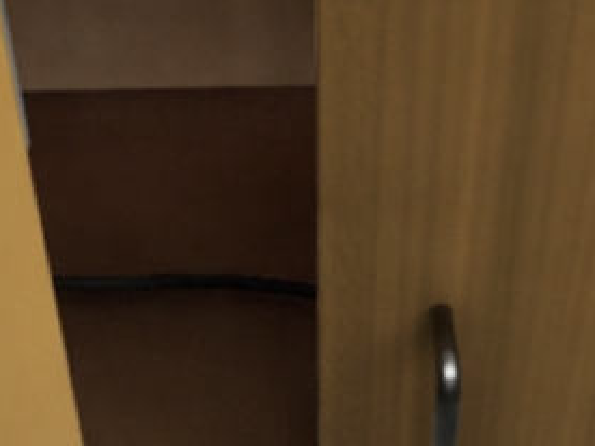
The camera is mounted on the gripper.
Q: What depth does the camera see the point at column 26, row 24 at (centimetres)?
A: 71.4
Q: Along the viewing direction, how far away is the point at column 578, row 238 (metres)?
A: 0.376
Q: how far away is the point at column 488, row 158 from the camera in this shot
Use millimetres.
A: 357
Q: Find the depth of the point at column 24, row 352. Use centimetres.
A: 15.8
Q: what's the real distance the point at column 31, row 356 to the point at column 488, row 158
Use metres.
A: 0.221
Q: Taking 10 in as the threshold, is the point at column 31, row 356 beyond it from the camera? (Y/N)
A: N
